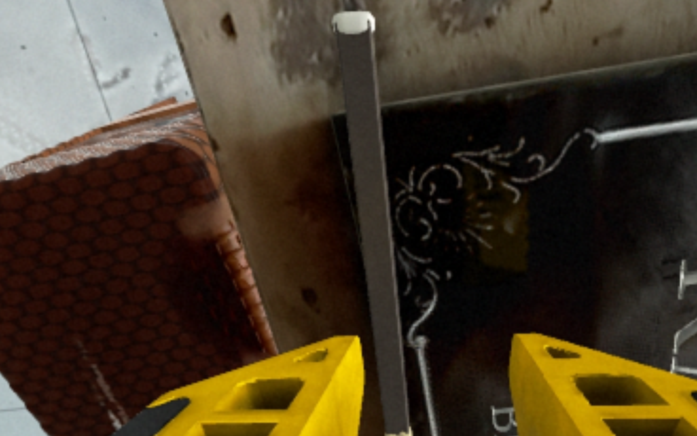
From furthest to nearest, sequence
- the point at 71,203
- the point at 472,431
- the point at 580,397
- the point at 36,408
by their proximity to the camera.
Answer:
the point at 36,408, the point at 71,203, the point at 472,431, the point at 580,397

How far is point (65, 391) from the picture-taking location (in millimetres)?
436

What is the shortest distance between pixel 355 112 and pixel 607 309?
92 mm

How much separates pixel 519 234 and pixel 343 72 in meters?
0.06

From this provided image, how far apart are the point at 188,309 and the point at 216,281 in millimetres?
41

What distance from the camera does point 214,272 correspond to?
37.5 centimetres

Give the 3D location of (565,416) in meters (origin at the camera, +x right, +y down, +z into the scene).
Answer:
(0.030, 0.028, 0.054)

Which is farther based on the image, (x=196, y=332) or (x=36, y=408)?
(x=36, y=408)

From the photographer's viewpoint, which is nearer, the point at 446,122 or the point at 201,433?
the point at 201,433

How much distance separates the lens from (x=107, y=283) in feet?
1.31

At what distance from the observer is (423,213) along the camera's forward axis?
0.390 ft

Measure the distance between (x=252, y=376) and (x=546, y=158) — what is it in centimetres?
8.7

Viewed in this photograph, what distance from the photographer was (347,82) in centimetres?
10.8

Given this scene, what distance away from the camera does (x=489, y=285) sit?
0.399 ft

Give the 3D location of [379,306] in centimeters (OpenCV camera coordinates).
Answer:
(1.0, 2.5, 12.4)

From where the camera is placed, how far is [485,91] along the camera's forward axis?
0.11 meters

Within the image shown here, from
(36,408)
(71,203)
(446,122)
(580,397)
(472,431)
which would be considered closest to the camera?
(580,397)

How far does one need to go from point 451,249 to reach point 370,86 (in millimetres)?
47

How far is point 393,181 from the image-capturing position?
0.12 metres

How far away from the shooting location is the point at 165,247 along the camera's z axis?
376 mm

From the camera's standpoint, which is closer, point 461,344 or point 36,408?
point 461,344

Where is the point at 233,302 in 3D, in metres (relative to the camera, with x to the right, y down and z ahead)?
(-0.090, 0.071, 0.379)

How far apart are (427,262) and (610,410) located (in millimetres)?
72
